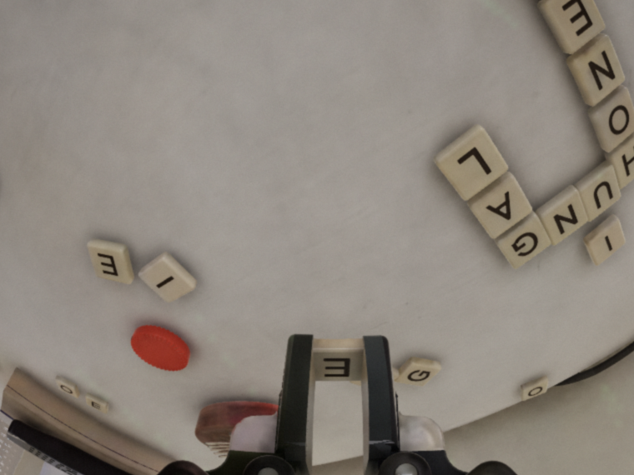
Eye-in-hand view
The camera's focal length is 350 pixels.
**Question:** Depth-wise, the red disc @ (167, 346) or the spot at pixel (352, 257): which comes first? Answer in a sentence.
**Answer:** That would be the spot at pixel (352, 257).

**Question:** Depth reading at the beige book @ (97, 437)? Tell me briefly.
**Answer:** Roughly 24cm from the viewpoint.

**Question:** Camera distance of the spot at pixel (389, 68)? Tell me briefly.
**Answer:** Estimated at 9cm.

**Question:** How far off is the spot at pixel (39, 196) from whoever took this picture? Answer in a sentence.
**Answer:** The camera is 12cm from the spot at pixel (39, 196).

**Question:** Depth estimate for the spot at pixel (183, 280), please. Tell me briefly.
**Answer:** Roughly 14cm.

**Question:** Estimate the distance from the camera to the spot at pixel (536, 39). Tell me briefly.
**Answer:** Somewhere near 8cm.

